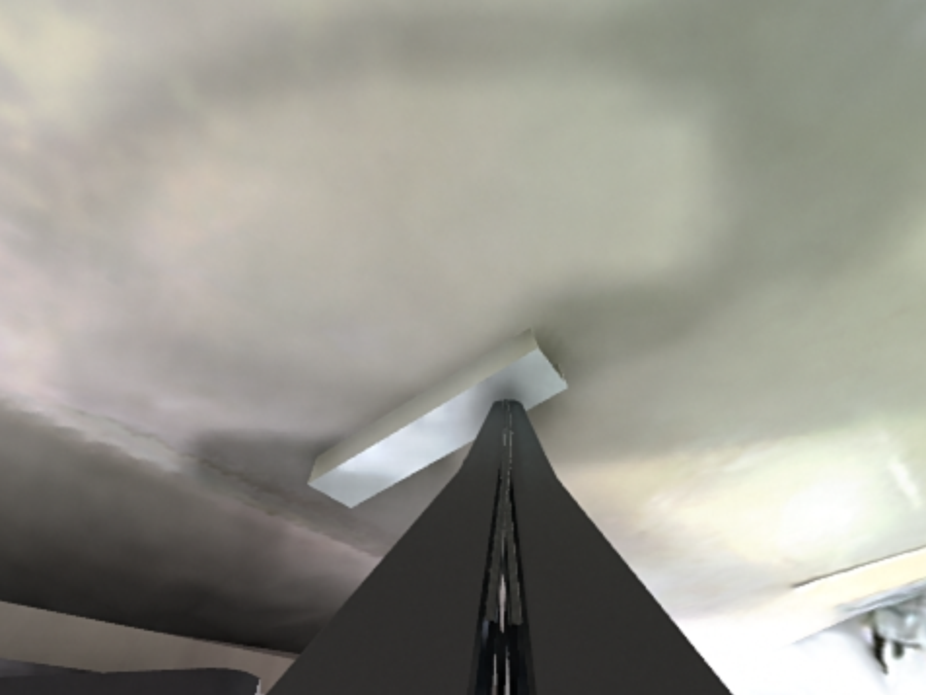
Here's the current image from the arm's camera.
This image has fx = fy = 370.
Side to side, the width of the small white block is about 0.7 in.
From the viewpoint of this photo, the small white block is 3.9 in away.
